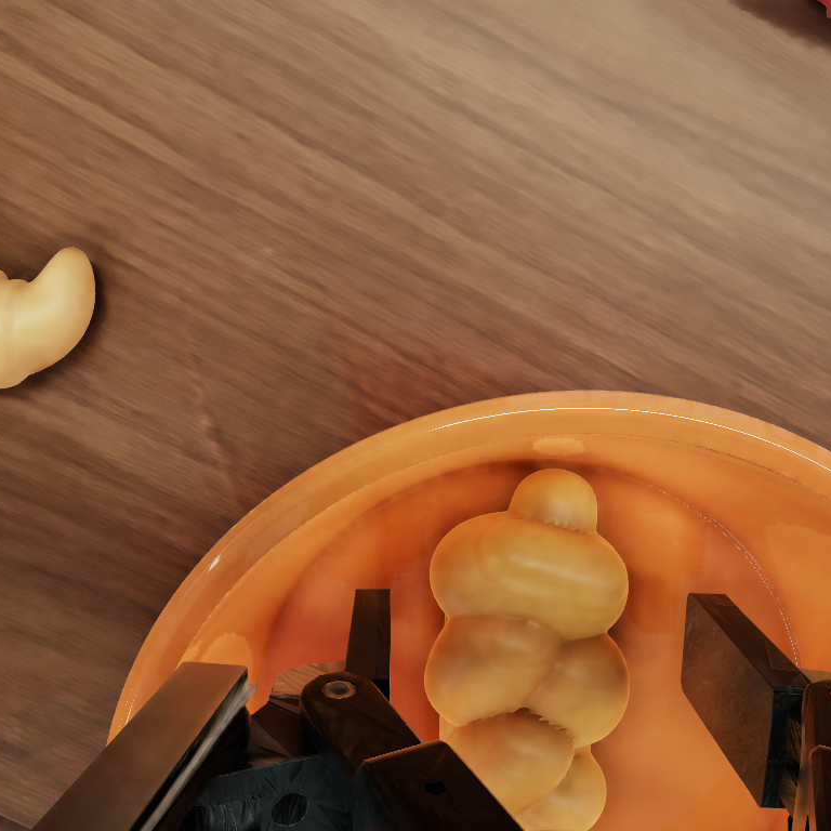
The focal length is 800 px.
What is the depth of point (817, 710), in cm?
11.1
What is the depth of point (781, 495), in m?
0.14
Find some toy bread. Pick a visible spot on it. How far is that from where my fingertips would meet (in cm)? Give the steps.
Where the fingertips would meet: at (531, 624), depth ≈ 16.6 cm
Toy bread: at (540, 717), depth ≈ 15.1 cm
Forward = object depth − fingertip depth = 15.1 − 16.6 = -1.5 cm
Right of the fingertips ≈ -0.1 cm
Down from the fingertips ≈ 1.4 cm
Straight-line distance = √(forward² + right² + down²) = √((-1.5)² + (-0.1)² + 1.4²) = 2.1 cm
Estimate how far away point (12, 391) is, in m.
0.17
